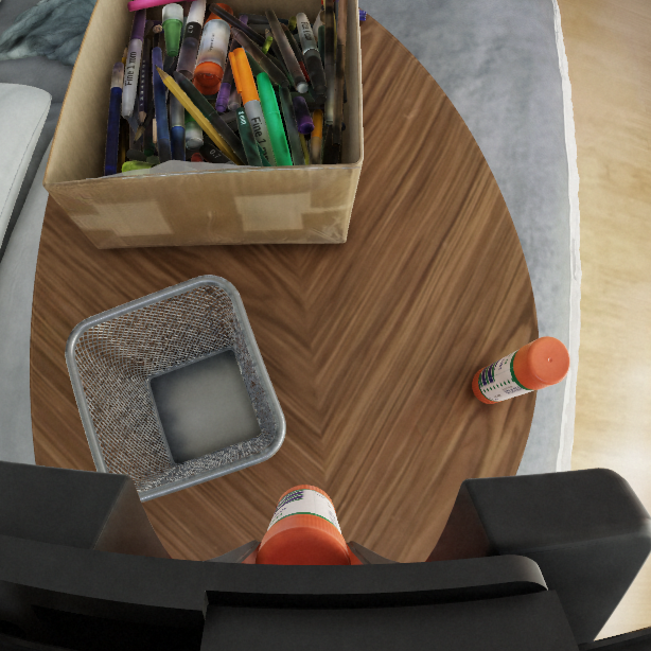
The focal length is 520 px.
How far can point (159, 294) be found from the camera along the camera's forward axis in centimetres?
26.3

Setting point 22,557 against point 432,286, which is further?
point 432,286

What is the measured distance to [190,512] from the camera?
340 mm

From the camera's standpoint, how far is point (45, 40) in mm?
1003

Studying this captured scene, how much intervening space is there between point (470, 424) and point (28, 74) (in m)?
1.232

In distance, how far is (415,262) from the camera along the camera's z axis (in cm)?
38.9

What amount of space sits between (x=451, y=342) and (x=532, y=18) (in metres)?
1.213

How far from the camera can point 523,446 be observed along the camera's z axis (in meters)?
0.357

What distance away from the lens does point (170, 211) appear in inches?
12.87

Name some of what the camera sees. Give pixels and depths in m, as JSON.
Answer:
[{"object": "dark pen", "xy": [330, 102], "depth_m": 0.356}, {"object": "grey mesh pen holder", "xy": [226, 428], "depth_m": 0.353}, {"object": "blue pen", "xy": [118, 78], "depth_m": 0.363}]

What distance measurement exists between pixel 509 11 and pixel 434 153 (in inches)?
41.48

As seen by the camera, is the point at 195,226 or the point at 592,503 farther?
the point at 195,226

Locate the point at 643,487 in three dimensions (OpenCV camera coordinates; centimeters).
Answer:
(89.8, 46.4, 125.2)

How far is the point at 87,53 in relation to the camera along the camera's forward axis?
317mm

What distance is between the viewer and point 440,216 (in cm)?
39.9

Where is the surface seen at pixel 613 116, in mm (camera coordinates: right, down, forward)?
(1030, -741, 1574)

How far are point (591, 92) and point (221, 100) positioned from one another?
1.754 meters

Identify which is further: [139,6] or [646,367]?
[646,367]
